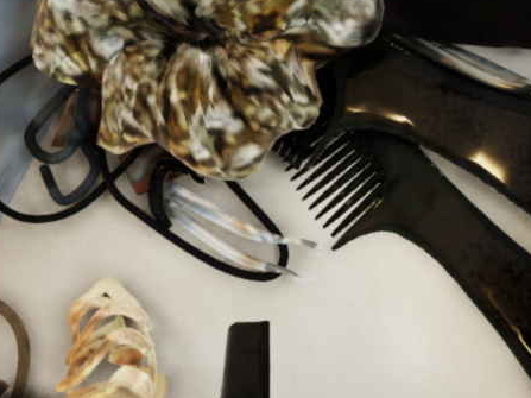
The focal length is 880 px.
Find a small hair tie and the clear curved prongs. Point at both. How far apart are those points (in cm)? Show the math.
Small hair tie: at (81, 127), depth: about 32.8 cm
Clear curved prongs: at (187, 199), depth: about 31.7 cm
Gap across the image: about 4.8 cm
Depth gap = 32.8 - 31.7 = 1.1 cm
Distance = sqrt(gap across the image^2 + depth gap^2) = sqrt(4.8^2 + 1.1^2) = 4.9 cm
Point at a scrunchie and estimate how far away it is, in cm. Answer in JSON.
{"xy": [136, 8], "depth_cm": 27.3}
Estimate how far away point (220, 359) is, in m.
0.310
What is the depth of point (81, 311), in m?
0.316
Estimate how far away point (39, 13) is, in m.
0.288
